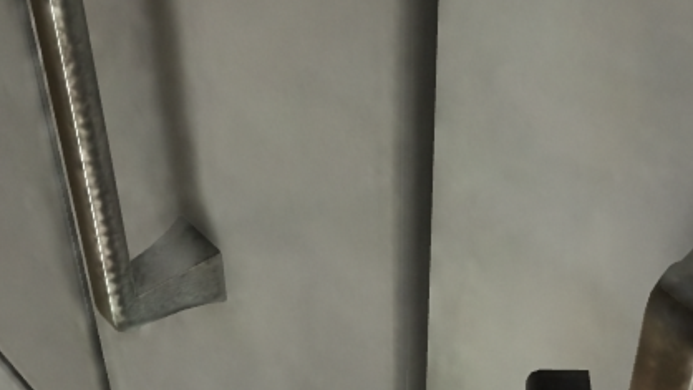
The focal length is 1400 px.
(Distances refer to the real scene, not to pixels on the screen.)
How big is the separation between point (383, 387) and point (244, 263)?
5.4 cm

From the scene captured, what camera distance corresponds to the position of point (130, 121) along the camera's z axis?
1.208 feet

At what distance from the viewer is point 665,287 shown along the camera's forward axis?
0.560 ft

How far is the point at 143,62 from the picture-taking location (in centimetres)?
34.3

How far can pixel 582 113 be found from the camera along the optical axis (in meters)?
0.21

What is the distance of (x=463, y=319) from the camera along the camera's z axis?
27.4cm

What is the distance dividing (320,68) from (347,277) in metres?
0.05

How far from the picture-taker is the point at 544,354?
0.26 meters

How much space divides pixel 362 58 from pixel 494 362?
0.07 m

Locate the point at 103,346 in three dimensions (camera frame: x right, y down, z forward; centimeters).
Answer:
(-8.3, 5.2, 48.2)

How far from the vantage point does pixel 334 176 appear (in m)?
0.29

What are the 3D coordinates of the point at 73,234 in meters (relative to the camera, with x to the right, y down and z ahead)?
(-0.088, 0.013, 0.458)

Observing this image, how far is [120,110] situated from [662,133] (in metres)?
0.20

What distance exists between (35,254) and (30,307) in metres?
0.05

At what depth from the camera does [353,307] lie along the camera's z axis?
0.31 meters

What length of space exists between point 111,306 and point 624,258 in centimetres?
16.4

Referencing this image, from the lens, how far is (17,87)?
0.43 meters

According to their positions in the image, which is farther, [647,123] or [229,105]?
[229,105]

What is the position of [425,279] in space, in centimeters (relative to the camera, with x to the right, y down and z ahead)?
(1.6, 1.8, 29.1)
